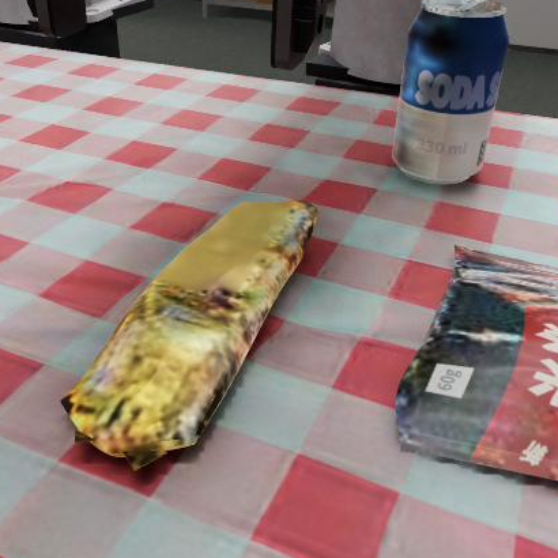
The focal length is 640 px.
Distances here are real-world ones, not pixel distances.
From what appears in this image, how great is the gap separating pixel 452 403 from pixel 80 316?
0.181 m

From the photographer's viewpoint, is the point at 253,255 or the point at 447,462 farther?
the point at 253,255

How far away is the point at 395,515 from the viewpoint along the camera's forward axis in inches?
9.09

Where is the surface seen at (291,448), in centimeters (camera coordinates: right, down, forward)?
(0.5, 6.6, 25.5)

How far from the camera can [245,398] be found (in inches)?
10.89

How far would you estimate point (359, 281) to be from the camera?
0.353 meters

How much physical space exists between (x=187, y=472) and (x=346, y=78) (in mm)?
511

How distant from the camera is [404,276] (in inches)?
14.08

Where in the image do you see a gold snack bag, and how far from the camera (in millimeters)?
(219,291), 305 millimeters

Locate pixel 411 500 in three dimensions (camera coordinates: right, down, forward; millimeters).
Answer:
(48, 80, 236)

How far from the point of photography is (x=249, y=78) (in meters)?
0.655

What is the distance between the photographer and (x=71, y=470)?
24.2 cm

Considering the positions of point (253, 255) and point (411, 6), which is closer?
point (253, 255)

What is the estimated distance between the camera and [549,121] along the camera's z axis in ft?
1.870

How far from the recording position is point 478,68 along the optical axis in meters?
0.404

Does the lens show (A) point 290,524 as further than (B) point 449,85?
No

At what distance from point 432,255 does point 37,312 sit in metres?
0.220

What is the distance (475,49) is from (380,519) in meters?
0.294
